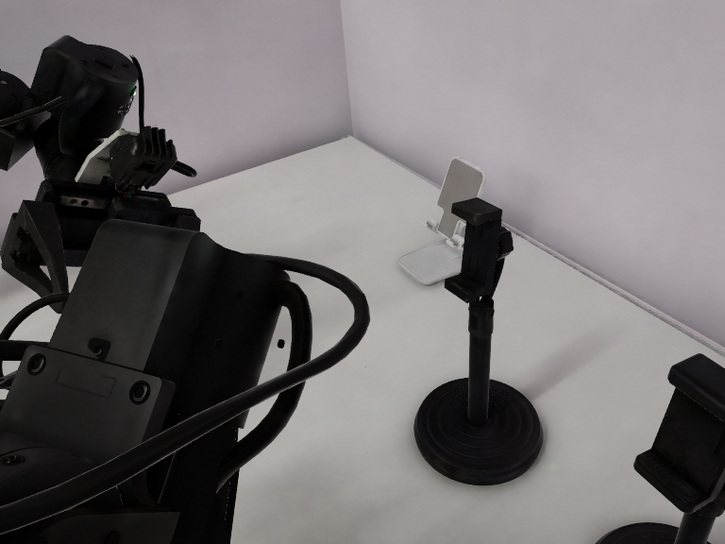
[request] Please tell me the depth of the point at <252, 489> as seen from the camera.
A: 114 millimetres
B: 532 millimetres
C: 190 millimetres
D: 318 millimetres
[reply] B
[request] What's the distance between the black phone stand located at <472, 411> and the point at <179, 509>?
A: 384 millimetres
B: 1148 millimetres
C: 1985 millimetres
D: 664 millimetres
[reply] A
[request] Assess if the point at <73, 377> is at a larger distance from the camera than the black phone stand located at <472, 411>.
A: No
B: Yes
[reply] A
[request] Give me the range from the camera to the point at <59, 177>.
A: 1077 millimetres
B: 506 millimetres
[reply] B
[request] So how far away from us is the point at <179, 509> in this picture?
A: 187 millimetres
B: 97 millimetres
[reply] A
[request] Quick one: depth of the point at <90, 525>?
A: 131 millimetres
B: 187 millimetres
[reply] A
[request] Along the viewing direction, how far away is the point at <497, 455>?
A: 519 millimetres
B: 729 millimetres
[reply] A
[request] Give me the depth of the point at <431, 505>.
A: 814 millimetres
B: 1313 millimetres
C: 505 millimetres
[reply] C
